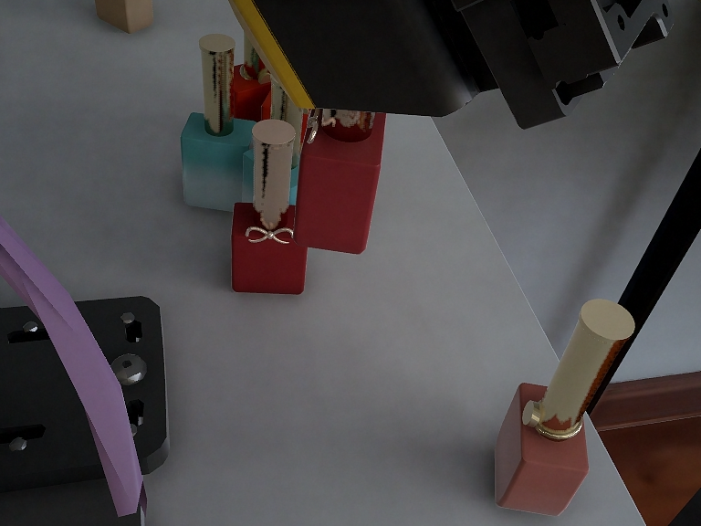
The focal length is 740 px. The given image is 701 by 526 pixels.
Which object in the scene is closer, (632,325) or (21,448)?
(632,325)

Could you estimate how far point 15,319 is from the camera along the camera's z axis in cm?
26.4

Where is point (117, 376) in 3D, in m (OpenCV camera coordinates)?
(-0.078, 0.038, 0.247)

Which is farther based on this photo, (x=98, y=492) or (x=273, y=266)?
(x=273, y=266)

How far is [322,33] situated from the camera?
148 mm

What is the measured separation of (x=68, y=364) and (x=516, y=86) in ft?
0.327

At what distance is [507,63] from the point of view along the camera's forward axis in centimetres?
12.1

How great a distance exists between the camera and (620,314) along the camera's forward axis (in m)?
0.202

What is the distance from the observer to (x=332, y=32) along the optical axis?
0.481ft

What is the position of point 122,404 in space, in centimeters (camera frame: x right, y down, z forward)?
(-4.5, 2.8, 14.8)

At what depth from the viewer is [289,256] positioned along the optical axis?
0.979 ft

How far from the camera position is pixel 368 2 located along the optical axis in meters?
0.138

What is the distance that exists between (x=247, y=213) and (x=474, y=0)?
201 mm

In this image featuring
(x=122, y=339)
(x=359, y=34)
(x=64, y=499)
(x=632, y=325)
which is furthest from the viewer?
(x=122, y=339)

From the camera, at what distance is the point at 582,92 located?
0.123 metres

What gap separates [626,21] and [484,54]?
0.022 m

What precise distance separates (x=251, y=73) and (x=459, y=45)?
8.78 inches
